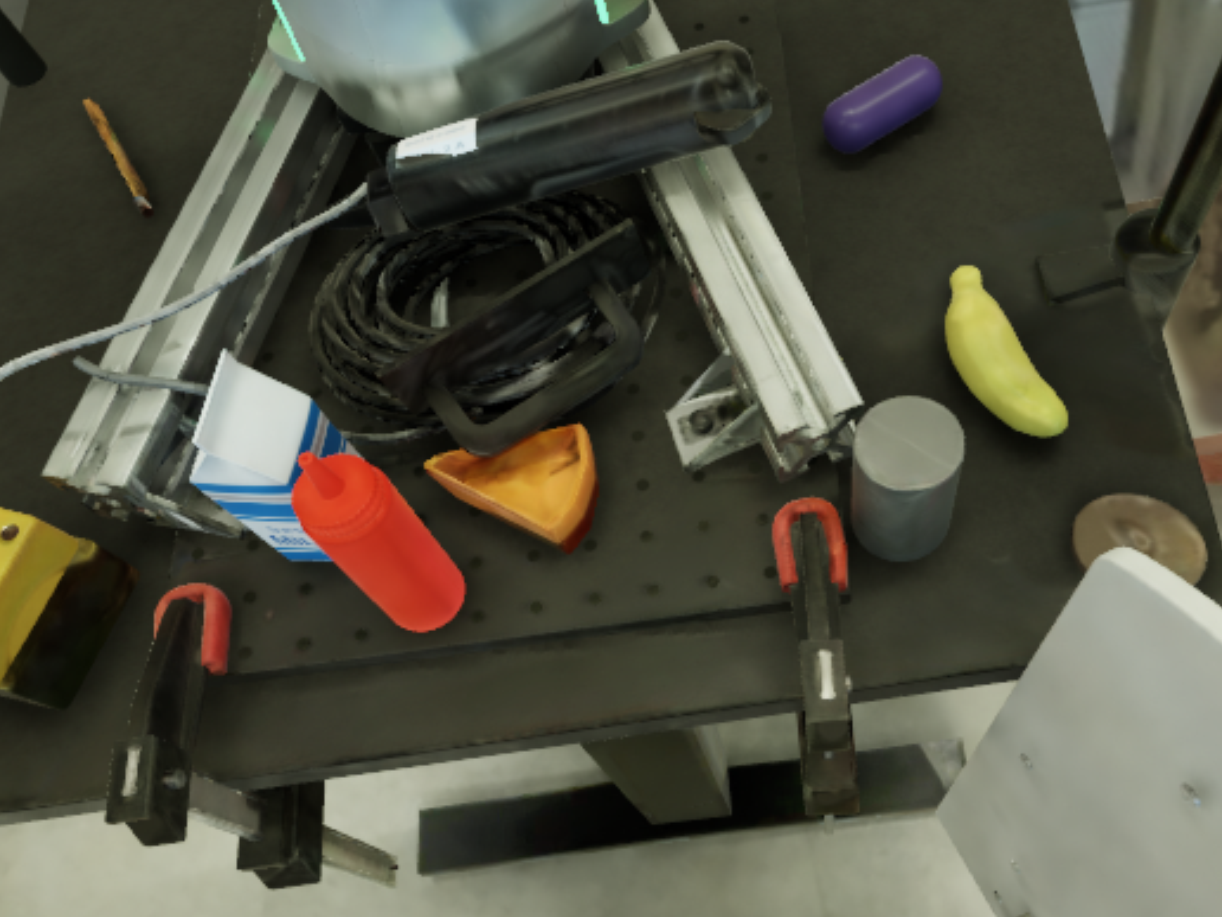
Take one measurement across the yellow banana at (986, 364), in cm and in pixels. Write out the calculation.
Physical size ≈ 2.9 cm
Edge pixels: (963, 379), (1020, 343)
Size in the image = √((1020 - 963)² + (379 - 343)²) = 67 px
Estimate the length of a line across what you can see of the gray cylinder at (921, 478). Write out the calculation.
Physical size ≈ 4.1 cm
Edge pixels: (853, 477), (959, 480)
Size in the image = √((959 - 853)² + (480 - 477)²) = 106 px
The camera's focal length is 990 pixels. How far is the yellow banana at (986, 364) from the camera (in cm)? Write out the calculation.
Distance = focal length × physical size / size in the image = 990 × 2.9 / 67 = 42.9 cm
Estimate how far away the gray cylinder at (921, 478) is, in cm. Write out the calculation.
Distance = focal length × physical size / size in the image = 990 × 4.1 / 106 = 38.3 cm
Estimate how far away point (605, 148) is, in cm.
43.3
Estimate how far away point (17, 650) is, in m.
0.407
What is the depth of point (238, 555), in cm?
44.7
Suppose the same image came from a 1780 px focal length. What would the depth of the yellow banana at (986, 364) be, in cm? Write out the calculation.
Distance = focal length × physical size / size in the image = 1780 × 2.9 / 67 = 77.0 cm
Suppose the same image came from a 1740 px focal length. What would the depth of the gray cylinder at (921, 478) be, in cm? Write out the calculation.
Distance = focal length × physical size / size in the image = 1740 × 4.1 / 106 = 67.3 cm
